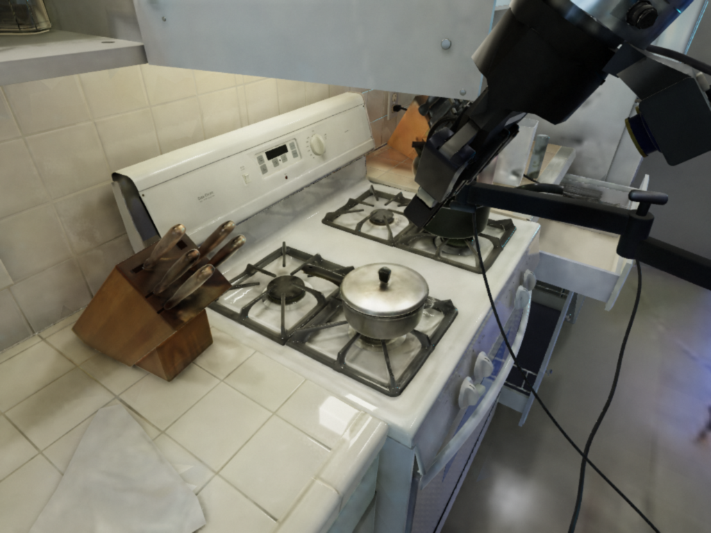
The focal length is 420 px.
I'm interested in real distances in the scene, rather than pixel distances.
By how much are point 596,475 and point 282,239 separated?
139.8 cm

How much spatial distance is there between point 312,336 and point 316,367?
0.093 meters

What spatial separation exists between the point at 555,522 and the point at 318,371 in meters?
1.178

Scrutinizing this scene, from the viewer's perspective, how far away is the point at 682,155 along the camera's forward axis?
0.198 metres

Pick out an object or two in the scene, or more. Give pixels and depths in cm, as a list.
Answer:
- grey-green cylinder [538, 146]: 132.4 cm
- burner grate [358, 375]: 69.6 cm

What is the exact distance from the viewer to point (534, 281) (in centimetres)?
102.2

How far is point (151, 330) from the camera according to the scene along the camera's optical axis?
1.948 ft

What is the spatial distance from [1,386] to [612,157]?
6.261 feet

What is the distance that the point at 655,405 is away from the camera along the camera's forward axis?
1.763 metres

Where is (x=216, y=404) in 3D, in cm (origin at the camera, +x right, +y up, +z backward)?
(-21.3, -21.2, -64.5)

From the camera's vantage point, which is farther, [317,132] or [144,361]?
[317,132]

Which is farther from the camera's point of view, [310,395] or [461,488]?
[461,488]

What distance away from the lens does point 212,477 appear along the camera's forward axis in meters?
0.554

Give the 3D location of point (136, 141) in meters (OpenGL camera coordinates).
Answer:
(-0.417, 0.237, -0.804)

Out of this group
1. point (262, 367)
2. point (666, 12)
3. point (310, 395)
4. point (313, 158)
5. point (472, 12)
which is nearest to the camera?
point (666, 12)

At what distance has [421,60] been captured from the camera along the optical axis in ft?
1.248

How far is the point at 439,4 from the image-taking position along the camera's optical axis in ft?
1.157

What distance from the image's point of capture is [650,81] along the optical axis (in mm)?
203
